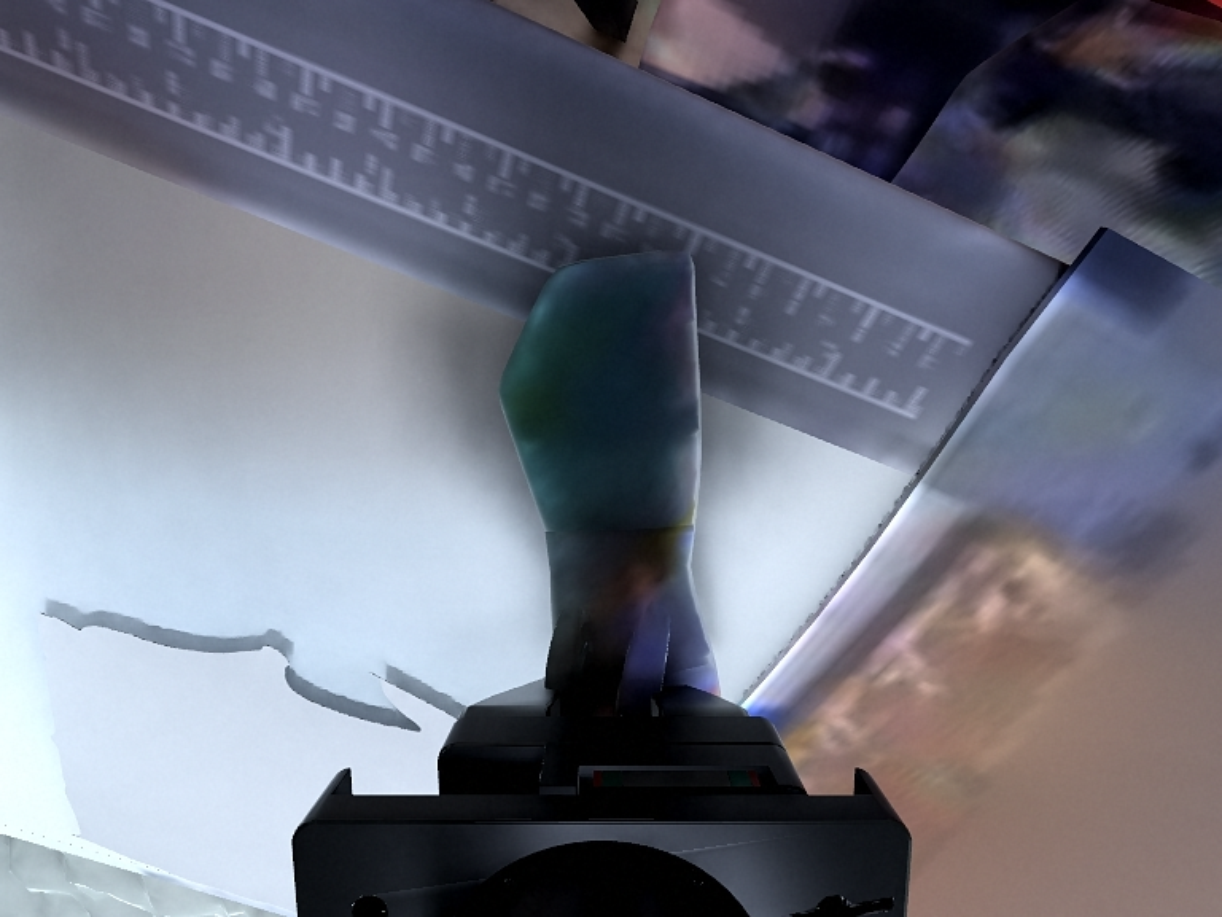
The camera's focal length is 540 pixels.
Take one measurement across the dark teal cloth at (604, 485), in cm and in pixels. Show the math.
Real size: about 5.2 cm
Endpoints: (530, 490), (699, 480)
Size in the image = sqrt((699 - 530)^2 + (490 - 480)^2) = 169 px
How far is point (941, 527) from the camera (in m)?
0.17
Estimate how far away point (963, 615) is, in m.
0.18
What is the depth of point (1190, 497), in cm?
15.3
